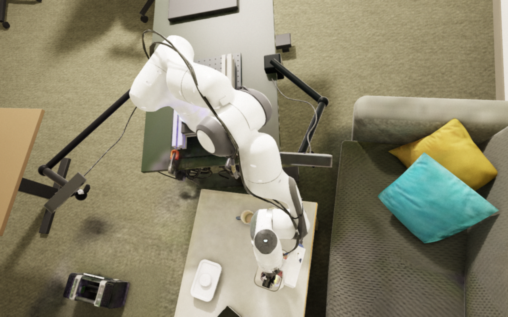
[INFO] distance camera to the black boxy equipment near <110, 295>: 191cm
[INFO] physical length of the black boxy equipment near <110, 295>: 34cm
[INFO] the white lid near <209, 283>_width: 11cm
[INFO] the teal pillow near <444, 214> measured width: 30cm
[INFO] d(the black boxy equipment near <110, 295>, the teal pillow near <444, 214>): 170cm
